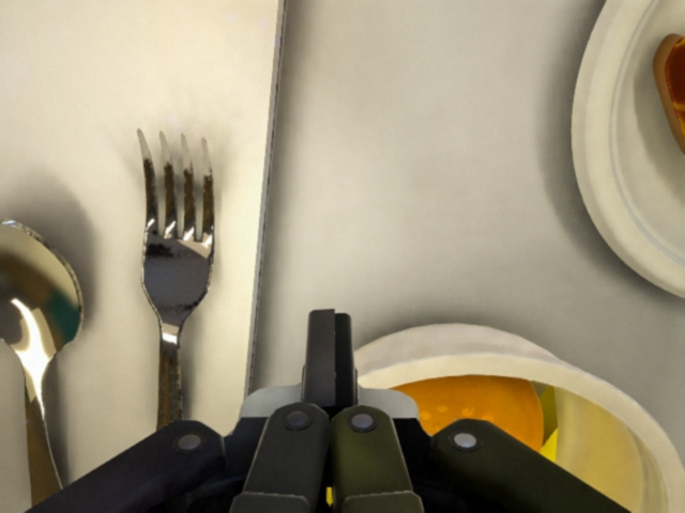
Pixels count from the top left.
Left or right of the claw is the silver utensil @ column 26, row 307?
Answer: left
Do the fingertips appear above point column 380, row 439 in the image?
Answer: yes
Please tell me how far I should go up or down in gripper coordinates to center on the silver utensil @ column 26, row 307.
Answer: 26 millimetres down
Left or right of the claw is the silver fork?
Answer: left
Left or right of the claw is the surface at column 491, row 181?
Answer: right
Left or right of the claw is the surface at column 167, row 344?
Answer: left
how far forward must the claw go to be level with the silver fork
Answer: 61 millimetres
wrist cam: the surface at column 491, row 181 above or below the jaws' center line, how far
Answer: 12 millimetres up
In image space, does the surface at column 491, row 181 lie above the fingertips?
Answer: yes
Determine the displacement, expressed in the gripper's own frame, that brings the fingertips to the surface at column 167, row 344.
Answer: 56 millimetres left, 34 millimetres down, 52 millimetres forward
